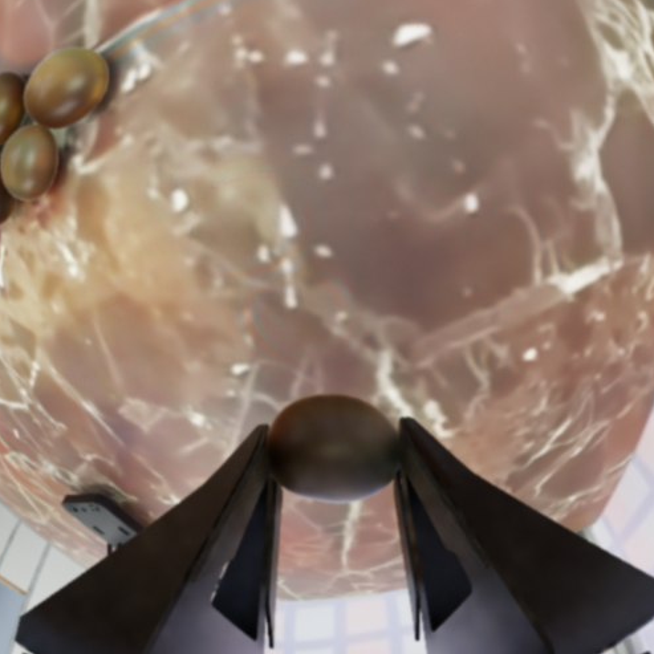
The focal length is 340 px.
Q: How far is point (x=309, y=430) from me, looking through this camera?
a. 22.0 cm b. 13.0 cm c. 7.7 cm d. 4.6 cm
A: c
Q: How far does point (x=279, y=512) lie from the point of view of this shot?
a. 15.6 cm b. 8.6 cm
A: b
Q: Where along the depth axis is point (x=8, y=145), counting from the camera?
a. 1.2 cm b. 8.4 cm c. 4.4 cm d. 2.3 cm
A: b
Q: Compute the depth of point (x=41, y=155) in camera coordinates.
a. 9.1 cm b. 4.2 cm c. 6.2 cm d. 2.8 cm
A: a
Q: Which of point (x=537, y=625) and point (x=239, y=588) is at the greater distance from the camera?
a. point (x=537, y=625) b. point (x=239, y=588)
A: b
